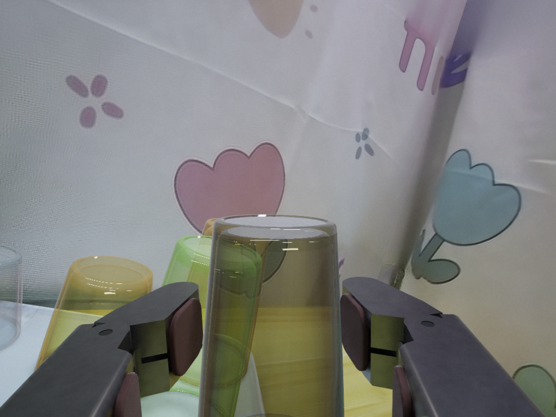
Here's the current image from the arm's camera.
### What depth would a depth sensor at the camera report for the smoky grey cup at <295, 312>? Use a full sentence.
The camera is separated from the smoky grey cup at <295, 312> by 15.9 centimeters.

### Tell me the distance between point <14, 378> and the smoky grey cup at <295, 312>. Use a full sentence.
A straight line from point <14, 378> to the smoky grey cup at <295, 312> would be 24.8 centimeters long.

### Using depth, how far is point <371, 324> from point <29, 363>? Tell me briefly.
Going straight from point <371, 324> to point <29, 363> covers 28.6 centimeters.

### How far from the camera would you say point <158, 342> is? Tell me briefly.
The camera depth at point <158, 342> is 15.2 centimeters.

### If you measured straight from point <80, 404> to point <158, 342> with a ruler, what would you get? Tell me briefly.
The distance from point <80, 404> to point <158, 342> is 5.4 centimeters.

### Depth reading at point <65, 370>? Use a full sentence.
Relative to the camera, point <65, 370> sits at a depth of 11.5 centimeters.

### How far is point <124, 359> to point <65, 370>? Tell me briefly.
Between point <124, 359> and point <65, 370>, the distance is 1.7 centimeters.

